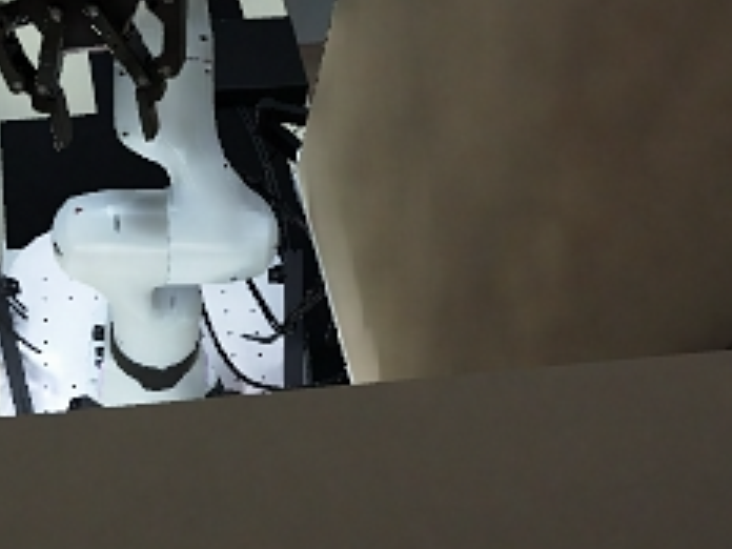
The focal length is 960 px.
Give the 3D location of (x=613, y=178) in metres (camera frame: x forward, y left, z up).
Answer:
(0.392, -0.082, 0.035)

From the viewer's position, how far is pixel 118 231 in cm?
101.0

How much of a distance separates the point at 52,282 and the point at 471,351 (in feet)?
3.518

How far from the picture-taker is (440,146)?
539 millimetres

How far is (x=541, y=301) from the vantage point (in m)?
0.447

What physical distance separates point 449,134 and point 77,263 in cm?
60.3

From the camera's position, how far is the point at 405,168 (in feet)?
1.928

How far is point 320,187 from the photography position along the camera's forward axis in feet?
2.491

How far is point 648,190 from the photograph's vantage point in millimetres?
373

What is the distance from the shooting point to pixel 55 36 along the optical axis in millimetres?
595

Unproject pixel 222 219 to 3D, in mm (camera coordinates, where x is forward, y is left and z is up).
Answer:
(1042, 159, 60)

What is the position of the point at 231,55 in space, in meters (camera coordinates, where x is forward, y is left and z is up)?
(1.779, 0.254, 0.406)

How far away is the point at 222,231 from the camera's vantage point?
104.2 centimetres

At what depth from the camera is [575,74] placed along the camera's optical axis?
1.350 feet
